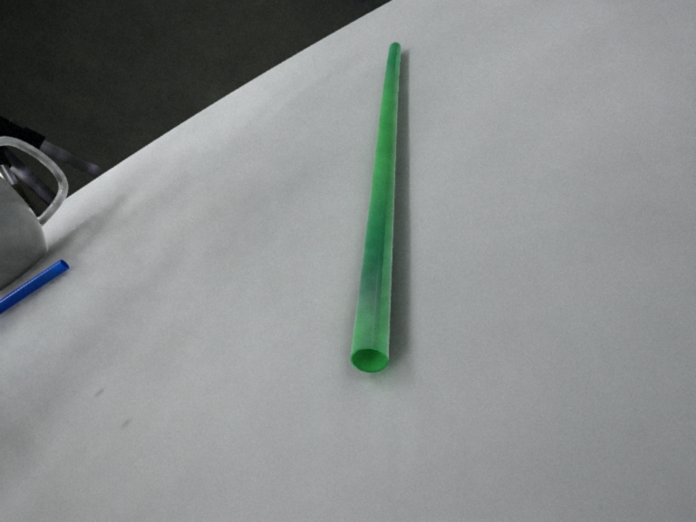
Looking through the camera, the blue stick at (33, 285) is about 28 centimeters away.
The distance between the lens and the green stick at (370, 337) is 9 centimeters.
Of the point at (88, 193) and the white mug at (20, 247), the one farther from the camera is the point at (88, 193).
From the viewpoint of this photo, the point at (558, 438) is 7 centimeters away.
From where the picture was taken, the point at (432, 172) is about 15 centimeters away.
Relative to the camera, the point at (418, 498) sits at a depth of 7 centimeters.
